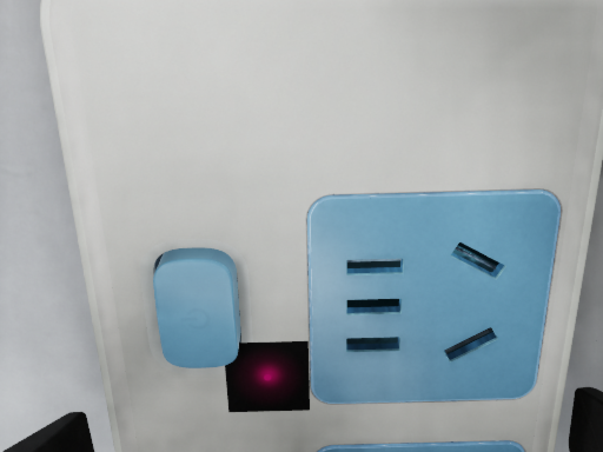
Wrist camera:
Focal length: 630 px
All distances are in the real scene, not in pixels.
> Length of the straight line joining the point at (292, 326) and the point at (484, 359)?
2.9 cm
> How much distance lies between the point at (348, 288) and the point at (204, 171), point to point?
2.6 cm
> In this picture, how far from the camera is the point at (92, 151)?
8.0 cm
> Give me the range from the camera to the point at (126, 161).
8.0 cm
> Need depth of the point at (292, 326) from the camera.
9.0 cm
